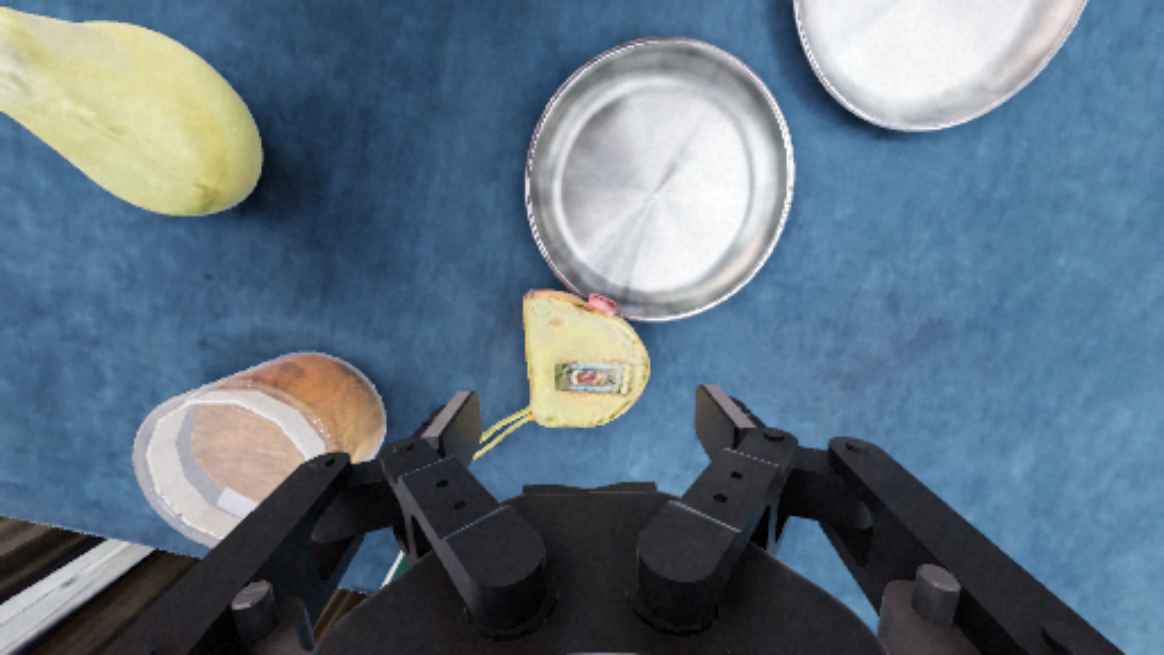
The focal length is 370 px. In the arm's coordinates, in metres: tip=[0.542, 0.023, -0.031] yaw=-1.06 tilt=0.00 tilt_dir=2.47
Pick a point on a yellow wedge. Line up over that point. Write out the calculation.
Yellow wedge: pixel (578, 340)
Spot straight below the gripper: (586, 370)
Offset right in the image ~ -0.004 m
Offset up in the image ~ 0.016 m
Image right, in the arm's axes = (cos(yaw), sin(yaw)) = (cos(-1.06), sin(-1.06)) = (0.489, -0.872)
Image up, in the arm's axes = (-sin(yaw), cos(yaw)) = (0.872, 0.489)
Move = offset right * image right + offset up * image up = -0.004 * (0.489, -0.872) + 0.016 * (0.872, 0.489) = (0.012, 0.011) m
Target = tip + move = (0.542, 0.023) + (0.012, 0.011) = (0.554, 0.034) m
Length of the move = sqrt(0.012**2 + 0.011**2) = 0.016 m
Already lined up (within 0.02 m)? 0.016 < 0.02, so yes
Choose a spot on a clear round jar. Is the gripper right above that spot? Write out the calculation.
Clear round jar: pixel (339, 390)
Spot straight below the gripper: (586, 370)
Offset right in the image ~ -0.135 m
Offset up in the image ~ -0.010 m
Image right, in the arm's axes = (cos(yaw), sin(yaw)) = (cos(-1.06), sin(-1.06)) = (0.489, -0.872)
Image up, in the arm's axes = (-sin(yaw), cos(yaw)) = (0.872, 0.489)
Move = offset right * image right + offset up * image up = -0.135 * (0.489, -0.872) + (-0.010) * (0.872, 0.489) = (-0.075, 0.113) m
Target = tip + move = (0.542, 0.023) + (-0.075, 0.113) = (0.467, 0.136) m
Length of the move = sqrt((-0.075)**2 + 0.113**2) = 0.136 m
Lined up (within 0.02 m)? 0.136 >= 0.02, so no
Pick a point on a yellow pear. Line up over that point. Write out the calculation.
Yellow pear: pixel (189, 114)
Spot straight below the gripper: (586, 370)
Offset right in the image ~ -0.161 m
Offset up in the image ~ 0.121 m
Image right, in the arm's axes = (cos(yaw), sin(yaw)) = (cos(-1.06), sin(-1.06)) = (0.489, -0.872)
Image up, in the arm's axes = (-sin(yaw), cos(yaw)) = (0.872, 0.489)
Move = offset right * image right + offset up * image up = -0.161 * (0.489, -0.872) + 0.121 * (0.872, 0.489) = (0.027, 0.200) m
Target = tip + move = (0.542, 0.023) + (0.027, 0.200) = (0.569, 0.223) m
Length of the move = sqrt(0.027**2 + 0.200**2) = 0.202 m
Already lined up (within 0.02 m)? 0.202 >= 0.02, so no
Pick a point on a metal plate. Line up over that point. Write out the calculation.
Metal plate: pixel (687, 126)
Spot straight below the gripper: (586, 370)
Offset right in the image ~ 0.056 m
Offset up in the image ~ 0.123 m
Image right, in the arm's axes = (cos(yaw), sin(yaw)) = (cos(-1.06), sin(-1.06)) = (0.489, -0.872)
Image up, in the arm's axes = (-sin(yaw), cos(yaw)) = (0.872, 0.489)
Move = offset right * image right + offset up * image up = 0.056 * (0.489, -0.872) + 0.123 * (0.872, 0.489) = (0.135, 0.011) m
Target = tip + move = (0.542, 0.023) + (0.135, 0.011) = (0.677, 0.034) m
Length of the move = sqrt(0.135**2 + 0.011**2) = 0.135 m
Already lined up (within 0.02 m)? 0.135 >= 0.02, so no
